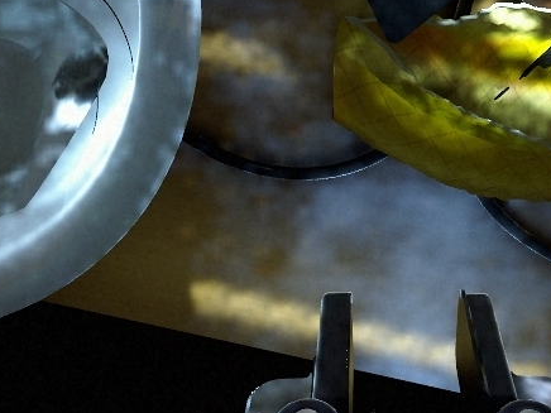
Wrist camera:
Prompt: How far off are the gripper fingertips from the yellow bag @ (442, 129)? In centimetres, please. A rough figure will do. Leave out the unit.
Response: 21

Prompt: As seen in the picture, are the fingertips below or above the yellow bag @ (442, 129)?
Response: below

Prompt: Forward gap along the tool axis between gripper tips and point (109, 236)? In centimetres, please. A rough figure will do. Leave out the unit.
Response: 8

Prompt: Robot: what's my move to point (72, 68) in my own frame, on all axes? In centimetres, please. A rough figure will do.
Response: left 13; up 2; forward 14

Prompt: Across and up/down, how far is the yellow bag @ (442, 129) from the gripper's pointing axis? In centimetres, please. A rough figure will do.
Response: right 3; down 3

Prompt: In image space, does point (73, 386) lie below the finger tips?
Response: yes

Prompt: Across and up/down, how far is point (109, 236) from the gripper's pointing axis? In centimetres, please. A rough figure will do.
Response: left 10; down 2

